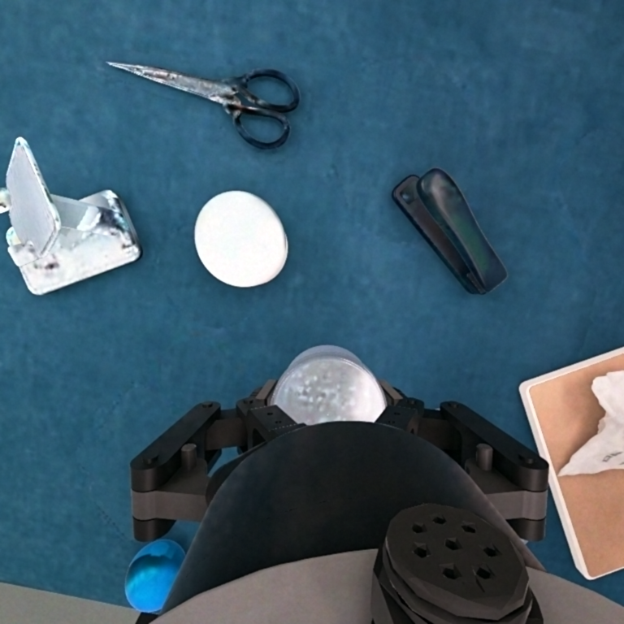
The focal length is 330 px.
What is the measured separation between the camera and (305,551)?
0.136 feet

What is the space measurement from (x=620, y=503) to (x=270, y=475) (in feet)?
1.39

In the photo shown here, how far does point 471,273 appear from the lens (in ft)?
0.94

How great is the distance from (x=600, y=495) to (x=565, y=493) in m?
0.03

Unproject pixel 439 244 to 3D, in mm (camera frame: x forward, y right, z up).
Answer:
(296, 115, 61)

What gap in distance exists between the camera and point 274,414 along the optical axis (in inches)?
5.21

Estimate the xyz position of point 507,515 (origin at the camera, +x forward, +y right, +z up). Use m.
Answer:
(0.104, 0.062, -0.064)

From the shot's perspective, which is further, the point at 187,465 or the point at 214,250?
the point at 214,250

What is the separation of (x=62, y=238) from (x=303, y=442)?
1.072 feet

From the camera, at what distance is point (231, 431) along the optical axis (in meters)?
0.15

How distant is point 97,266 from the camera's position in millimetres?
295

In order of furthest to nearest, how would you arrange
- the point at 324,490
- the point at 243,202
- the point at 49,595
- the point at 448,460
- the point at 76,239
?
the point at 49,595 > the point at 76,239 > the point at 243,202 > the point at 448,460 > the point at 324,490

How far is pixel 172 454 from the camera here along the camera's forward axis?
0.365ft

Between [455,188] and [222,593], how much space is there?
0.904 ft

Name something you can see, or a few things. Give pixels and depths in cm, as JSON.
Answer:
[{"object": "scissors", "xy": [216, 93], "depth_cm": 28.5}, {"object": "black stapler", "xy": [447, 227], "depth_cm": 25.9}]

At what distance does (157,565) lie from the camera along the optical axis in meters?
0.29

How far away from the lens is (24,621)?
1148mm

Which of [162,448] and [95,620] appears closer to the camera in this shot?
[162,448]
